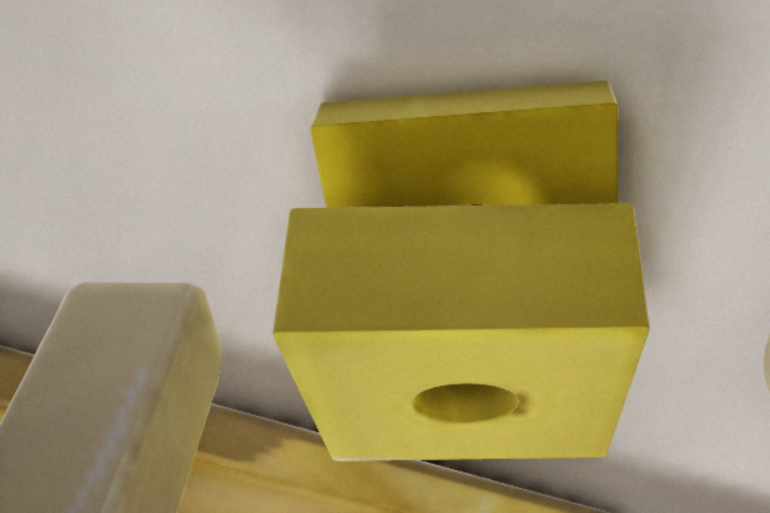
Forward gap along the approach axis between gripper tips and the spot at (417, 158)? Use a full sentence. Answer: The axial distance from the jaws to the spot at (417, 158) is 33 millimeters.
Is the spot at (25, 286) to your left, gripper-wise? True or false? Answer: true
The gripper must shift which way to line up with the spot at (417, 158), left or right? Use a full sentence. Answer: The side of the gripper that the spot at (417, 158) is on is the left.
